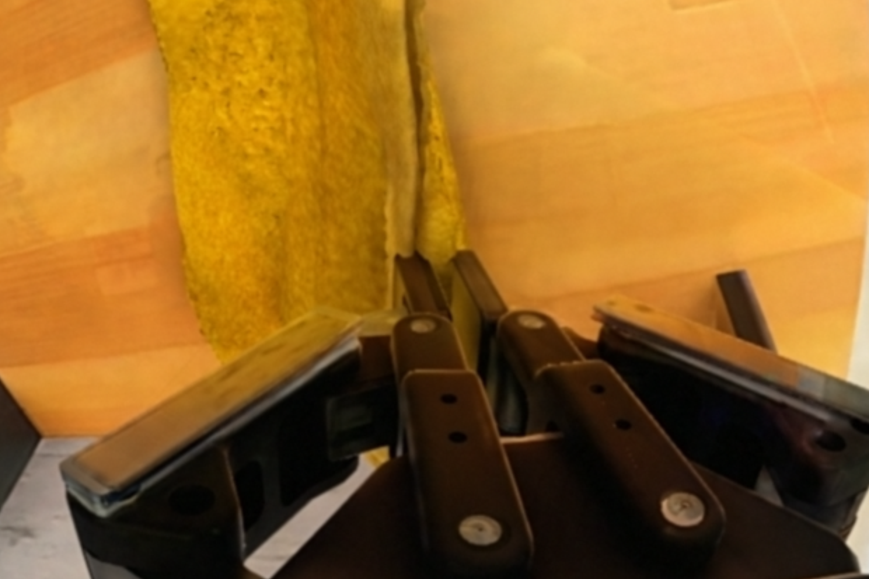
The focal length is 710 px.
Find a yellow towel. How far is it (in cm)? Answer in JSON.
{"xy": [306, 181], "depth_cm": 20.9}
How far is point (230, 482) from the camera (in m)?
0.086
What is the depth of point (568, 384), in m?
0.100
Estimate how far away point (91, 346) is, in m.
0.300
